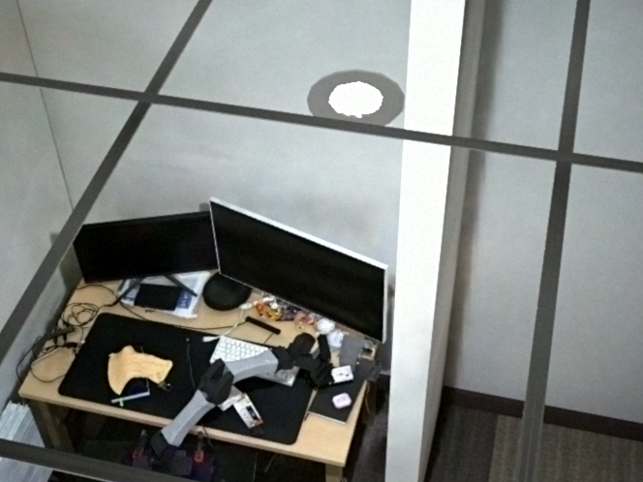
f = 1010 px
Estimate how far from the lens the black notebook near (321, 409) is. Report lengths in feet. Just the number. 11.7
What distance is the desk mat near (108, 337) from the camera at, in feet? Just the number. 12.5
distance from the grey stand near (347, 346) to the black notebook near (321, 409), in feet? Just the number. 0.8
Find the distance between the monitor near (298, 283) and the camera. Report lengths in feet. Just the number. 12.0
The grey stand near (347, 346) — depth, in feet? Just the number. 12.0
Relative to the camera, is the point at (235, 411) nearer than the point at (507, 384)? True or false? True
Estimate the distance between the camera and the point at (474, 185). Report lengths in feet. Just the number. 11.7
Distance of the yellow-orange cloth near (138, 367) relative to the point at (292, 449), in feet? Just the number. 2.1
